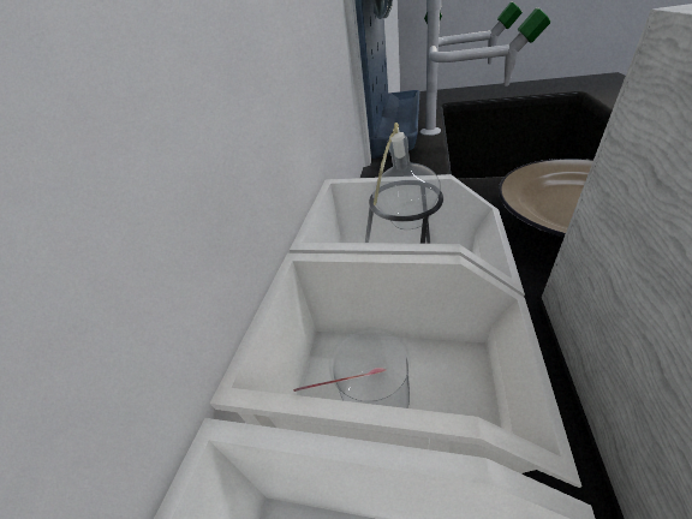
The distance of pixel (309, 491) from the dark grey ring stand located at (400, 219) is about 24 cm.
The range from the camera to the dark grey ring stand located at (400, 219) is 31 cm.
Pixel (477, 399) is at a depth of 28 cm.
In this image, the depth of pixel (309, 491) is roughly 22 cm.
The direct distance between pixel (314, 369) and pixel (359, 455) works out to 17 cm.
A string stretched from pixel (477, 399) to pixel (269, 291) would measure 21 cm.
